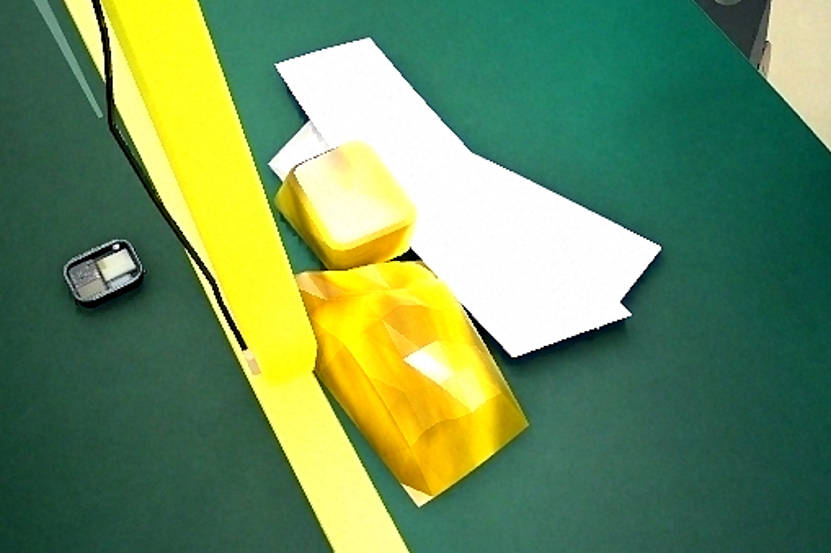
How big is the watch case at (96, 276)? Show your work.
True size ≈ 4.4 cm
Edge pixels: (70, 289), (137, 257)
Size in the image = √((137 − 70)² + (289 − 257)²) = 74 px
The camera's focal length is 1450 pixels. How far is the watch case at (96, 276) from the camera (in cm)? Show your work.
Distance from the camera = focal length × true size / size in the image = 1450 × 4.4 / 74 = 86.2 cm
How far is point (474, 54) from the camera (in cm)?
97.3
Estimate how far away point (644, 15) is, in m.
0.98
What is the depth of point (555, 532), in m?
0.76
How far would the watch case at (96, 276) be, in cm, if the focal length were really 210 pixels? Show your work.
Distance from the camera = focal length × true size / size in the image = 210 × 4.4 / 74 = 12.5 cm
